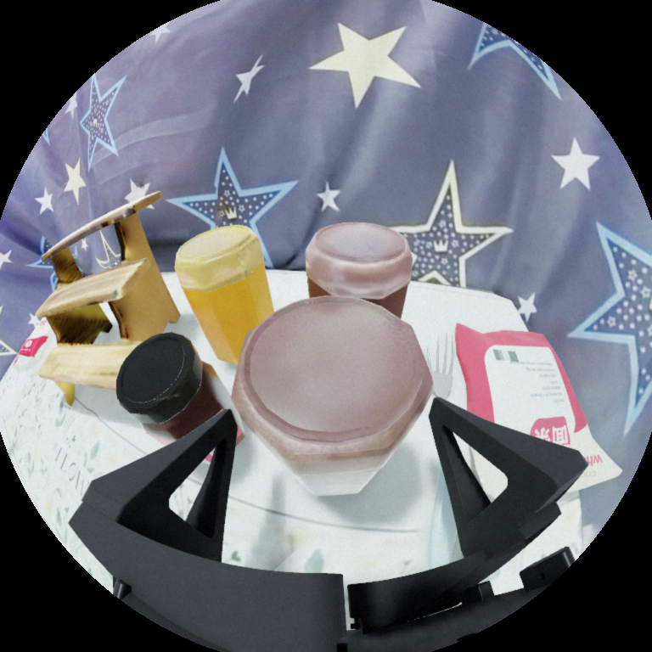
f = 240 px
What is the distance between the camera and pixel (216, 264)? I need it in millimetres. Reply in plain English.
Maybe 138 millimetres.
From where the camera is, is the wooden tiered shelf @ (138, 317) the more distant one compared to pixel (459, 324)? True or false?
false
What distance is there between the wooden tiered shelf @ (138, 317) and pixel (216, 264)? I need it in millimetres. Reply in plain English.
Close to 124 millimetres.
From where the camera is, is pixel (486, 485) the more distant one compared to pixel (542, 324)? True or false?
false
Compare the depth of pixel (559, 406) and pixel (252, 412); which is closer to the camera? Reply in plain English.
Pixel (252, 412), it seems.
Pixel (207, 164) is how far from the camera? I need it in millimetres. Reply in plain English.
Around 237 millimetres.
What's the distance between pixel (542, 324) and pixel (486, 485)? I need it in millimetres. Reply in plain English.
Around 235 millimetres, point to point.
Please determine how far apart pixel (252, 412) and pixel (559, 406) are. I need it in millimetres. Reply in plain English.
Estimated: 235 millimetres.
